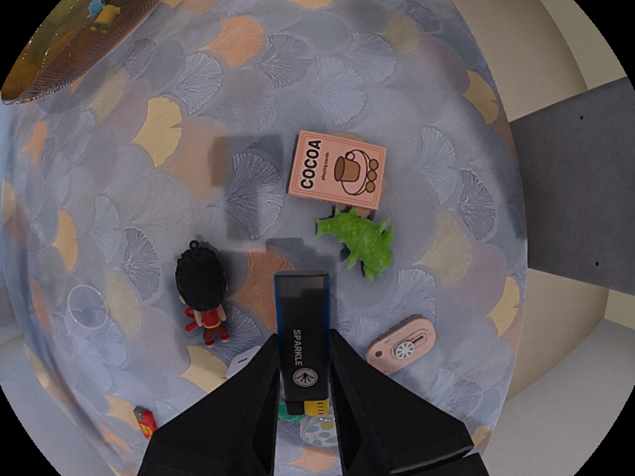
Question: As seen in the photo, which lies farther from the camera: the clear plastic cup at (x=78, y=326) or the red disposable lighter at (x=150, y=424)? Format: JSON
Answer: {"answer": "red disposable lighter"}

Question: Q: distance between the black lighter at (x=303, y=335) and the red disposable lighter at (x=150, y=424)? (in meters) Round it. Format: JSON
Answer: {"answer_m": 0.23}

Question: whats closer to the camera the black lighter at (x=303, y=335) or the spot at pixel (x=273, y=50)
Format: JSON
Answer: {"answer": "black lighter at (x=303, y=335)"}

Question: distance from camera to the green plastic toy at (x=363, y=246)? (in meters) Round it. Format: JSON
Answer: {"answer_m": 0.14}

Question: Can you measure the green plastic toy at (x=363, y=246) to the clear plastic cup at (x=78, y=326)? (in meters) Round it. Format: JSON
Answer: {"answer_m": 0.23}

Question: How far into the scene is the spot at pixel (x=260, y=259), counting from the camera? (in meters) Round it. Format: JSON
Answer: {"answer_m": 0.15}

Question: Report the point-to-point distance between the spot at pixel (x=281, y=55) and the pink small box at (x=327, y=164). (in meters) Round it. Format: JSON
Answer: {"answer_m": 0.09}

